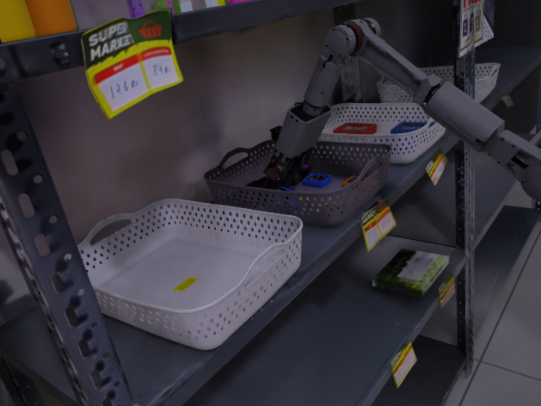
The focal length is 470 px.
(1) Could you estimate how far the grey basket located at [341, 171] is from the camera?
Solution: ~1050 mm
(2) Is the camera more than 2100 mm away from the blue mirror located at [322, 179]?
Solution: no
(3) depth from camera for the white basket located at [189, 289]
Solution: ~728 mm
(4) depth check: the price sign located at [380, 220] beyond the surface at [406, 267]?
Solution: no
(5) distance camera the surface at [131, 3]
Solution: ~698 mm
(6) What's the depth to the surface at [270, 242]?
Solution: ~775 mm
